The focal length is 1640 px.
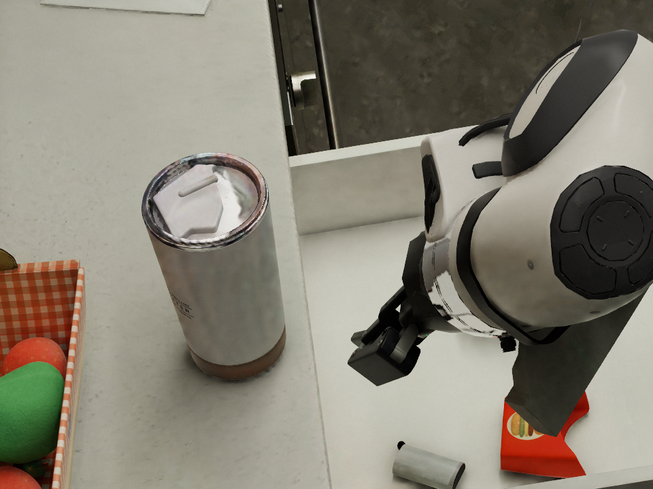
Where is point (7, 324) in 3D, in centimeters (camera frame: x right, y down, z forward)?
(-23.7, 5.9, 122.0)

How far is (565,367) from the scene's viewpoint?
3.382 feet

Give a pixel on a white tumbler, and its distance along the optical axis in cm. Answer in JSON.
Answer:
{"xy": [206, 280], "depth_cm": 112.9}

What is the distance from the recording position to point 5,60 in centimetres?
149.8

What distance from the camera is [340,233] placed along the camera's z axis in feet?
5.016

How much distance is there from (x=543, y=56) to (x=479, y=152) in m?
1.723

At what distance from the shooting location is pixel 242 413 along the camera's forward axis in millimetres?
1208

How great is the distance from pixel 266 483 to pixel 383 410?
0.246 metres

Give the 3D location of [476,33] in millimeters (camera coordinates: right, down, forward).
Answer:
(250, -352, 2741)

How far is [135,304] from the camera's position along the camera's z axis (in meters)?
1.289

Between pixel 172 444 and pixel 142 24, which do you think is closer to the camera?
pixel 172 444

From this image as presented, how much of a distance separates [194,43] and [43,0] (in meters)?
0.165

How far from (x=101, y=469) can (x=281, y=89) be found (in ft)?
1.835

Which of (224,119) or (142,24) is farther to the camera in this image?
(142,24)

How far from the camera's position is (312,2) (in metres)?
1.946

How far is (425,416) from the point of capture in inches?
54.46

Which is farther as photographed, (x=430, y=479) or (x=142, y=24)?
(x=142, y=24)

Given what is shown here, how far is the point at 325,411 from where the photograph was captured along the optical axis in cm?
139.8

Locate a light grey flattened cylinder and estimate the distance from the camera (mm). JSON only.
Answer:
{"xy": [437, 465], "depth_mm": 1331}

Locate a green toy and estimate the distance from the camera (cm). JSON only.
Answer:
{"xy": [6, 422], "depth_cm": 112.1}
